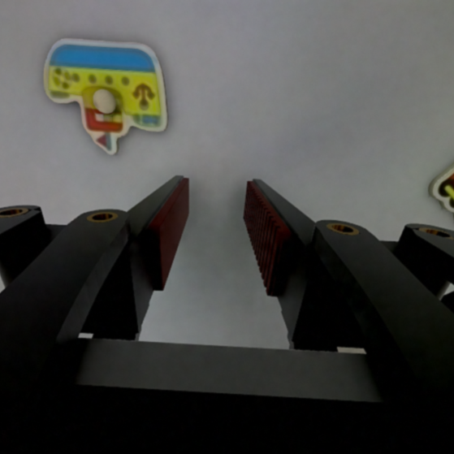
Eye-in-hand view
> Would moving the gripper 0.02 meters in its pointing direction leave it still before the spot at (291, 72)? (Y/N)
Y
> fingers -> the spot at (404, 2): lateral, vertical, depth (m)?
0.104 right / 0.100 up / 0.051 forward
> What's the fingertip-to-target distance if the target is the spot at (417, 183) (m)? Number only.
0.156
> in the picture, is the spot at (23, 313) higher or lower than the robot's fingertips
lower
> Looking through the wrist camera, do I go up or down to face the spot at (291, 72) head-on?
up
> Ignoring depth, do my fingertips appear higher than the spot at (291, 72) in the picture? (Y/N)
N
